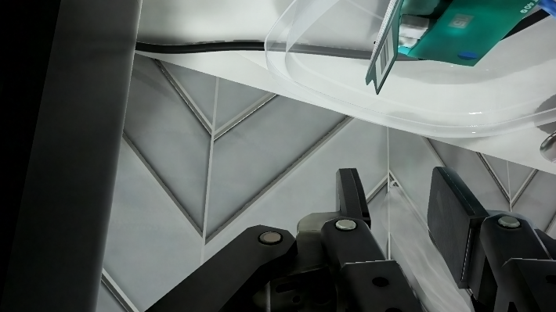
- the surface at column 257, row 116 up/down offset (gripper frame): down by 3.2 cm
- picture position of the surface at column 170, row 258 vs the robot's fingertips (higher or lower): lower
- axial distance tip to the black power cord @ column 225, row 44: 15.1 cm
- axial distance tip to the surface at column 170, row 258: 10.7 cm
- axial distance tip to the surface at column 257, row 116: 19.1 cm
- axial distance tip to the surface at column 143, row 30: 15.0 cm
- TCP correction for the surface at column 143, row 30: left by 11.7 cm / up by 3.1 cm
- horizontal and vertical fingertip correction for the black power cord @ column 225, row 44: left by 7.1 cm / up by 2.3 cm
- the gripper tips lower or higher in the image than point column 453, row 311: higher
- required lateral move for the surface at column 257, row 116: left
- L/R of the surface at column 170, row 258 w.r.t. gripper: left
